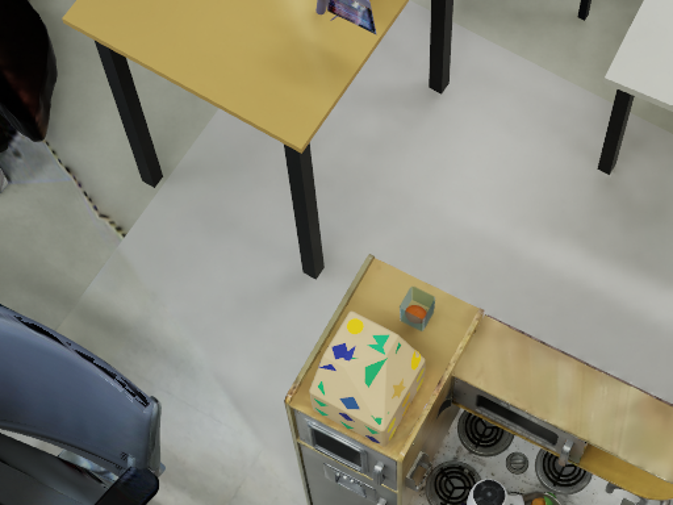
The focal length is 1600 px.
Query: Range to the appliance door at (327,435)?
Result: roughly 341 cm
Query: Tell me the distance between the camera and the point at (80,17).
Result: roughly 388 cm
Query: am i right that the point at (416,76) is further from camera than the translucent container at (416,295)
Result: yes
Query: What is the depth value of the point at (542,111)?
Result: roughly 477 cm
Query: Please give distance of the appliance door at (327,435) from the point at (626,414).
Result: roughly 63 cm
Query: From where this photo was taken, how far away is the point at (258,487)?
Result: roughly 435 cm
